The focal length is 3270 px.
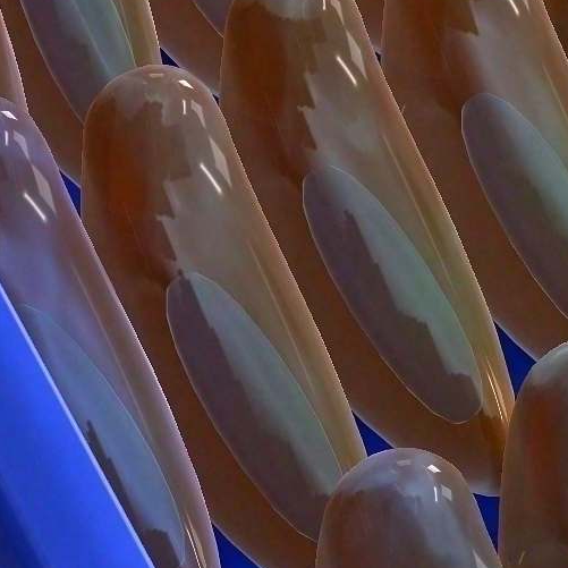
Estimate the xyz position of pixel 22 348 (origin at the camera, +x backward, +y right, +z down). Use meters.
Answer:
(-0.456, -0.036, 0.009)

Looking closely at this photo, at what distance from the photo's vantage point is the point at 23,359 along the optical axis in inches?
17.91

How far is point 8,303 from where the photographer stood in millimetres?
462

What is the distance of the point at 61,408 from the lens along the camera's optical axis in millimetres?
451

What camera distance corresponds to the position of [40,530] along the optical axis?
437mm

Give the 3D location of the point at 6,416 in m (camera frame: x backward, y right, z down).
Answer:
(-0.448, -0.038, 0.018)

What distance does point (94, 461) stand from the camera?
446 millimetres

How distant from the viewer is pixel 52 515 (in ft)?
1.440

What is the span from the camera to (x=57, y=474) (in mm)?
443

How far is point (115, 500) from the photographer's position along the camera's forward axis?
1.452 ft

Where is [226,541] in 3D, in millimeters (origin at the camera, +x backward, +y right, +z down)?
(-554, -10, 44)

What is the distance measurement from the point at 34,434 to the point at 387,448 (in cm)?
13.5

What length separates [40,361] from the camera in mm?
456
